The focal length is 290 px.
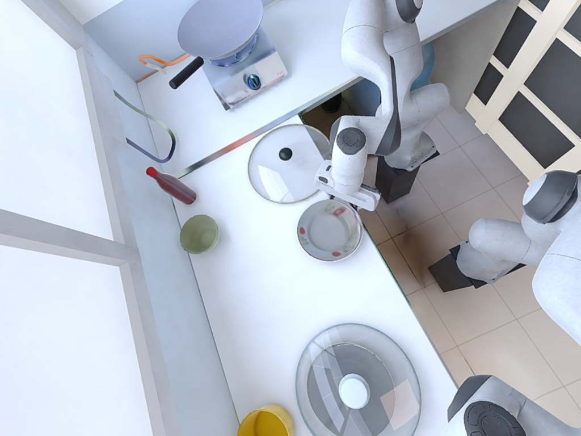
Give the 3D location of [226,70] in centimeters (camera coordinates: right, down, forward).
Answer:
(-24.7, -57.3, 111.8)

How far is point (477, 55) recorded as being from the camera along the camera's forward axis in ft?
4.606

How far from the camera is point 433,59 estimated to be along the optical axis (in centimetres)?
133.5

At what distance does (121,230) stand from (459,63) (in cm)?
177.7

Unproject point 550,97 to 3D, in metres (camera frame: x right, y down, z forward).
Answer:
(1.107, -0.513, 1.227)

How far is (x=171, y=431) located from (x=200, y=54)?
1.164m

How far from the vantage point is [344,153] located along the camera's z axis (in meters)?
0.677

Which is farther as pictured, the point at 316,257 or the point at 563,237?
the point at 316,257

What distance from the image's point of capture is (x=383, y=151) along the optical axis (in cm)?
74.9

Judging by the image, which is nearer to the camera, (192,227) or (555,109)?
(192,227)

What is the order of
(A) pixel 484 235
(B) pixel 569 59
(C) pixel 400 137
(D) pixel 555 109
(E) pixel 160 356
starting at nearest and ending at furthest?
(E) pixel 160 356 → (C) pixel 400 137 → (A) pixel 484 235 → (B) pixel 569 59 → (D) pixel 555 109

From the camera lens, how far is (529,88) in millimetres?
1302

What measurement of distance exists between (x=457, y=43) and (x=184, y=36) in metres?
1.339

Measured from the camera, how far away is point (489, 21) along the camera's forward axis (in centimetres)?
125.4

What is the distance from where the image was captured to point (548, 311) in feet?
1.454

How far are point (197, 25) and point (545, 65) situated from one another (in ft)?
4.666

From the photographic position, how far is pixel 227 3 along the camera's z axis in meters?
1.133
